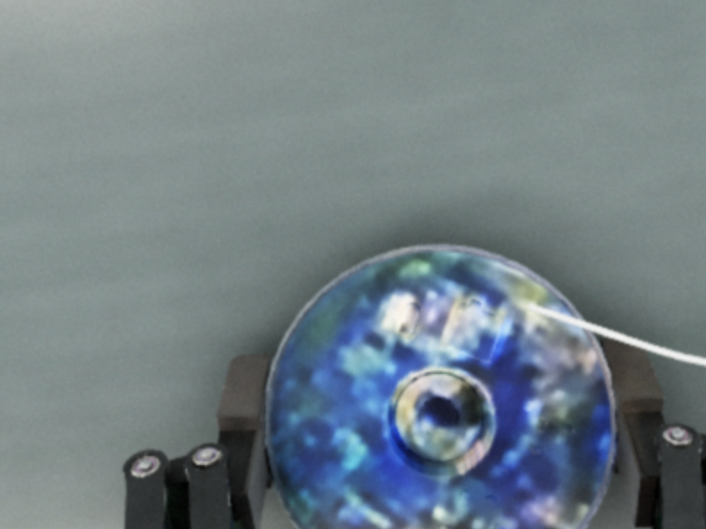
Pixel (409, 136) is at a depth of 19.0 cm.
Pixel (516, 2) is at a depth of 18.9 cm.
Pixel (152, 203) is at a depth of 19.5 cm.
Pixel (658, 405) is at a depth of 15.4 cm.
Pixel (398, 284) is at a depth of 16.3 cm.
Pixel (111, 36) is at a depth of 19.6 cm.
